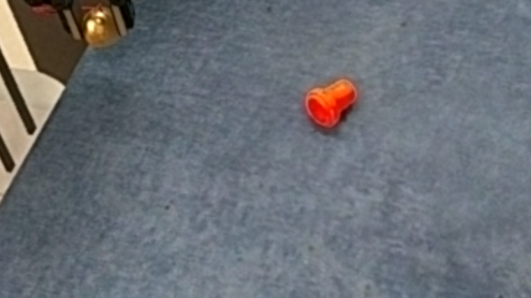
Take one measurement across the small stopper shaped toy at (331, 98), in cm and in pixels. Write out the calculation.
Real size ≈ 4.0 cm
Endpoints: (313, 117), (348, 82)
Size in pixels = √((348 − 313)² + (117 − 82)²) = 49 px
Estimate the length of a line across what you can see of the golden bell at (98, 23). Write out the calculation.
Real size ≈ 3.3 cm
Endpoints: (92, 7), (106, 46)
Size in pixels = √((106 − 92)² + (46 − 7)²) = 41 px
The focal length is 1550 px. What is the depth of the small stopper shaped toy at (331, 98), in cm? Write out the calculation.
Depth = focal length × real size ÷ size in pixels = 1550 × 4.0 ÷ 49 = 126.5 cm
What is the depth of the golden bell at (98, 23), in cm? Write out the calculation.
Depth = focal length × real size ÷ size in pixels = 1550 × 3.3 ÷ 41 = 124.8 cm
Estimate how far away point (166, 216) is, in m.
1.205
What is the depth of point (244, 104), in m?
1.266
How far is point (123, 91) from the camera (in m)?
1.285
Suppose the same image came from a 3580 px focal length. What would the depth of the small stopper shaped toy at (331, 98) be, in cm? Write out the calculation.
Depth = focal length × real size ÷ size in pixels = 3580 × 4.0 ÷ 49 = 292.2 cm
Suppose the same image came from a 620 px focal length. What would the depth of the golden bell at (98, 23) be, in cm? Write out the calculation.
Depth = focal length × real size ÷ size in pixels = 620 × 3.3 ÷ 41 = 49.9 cm
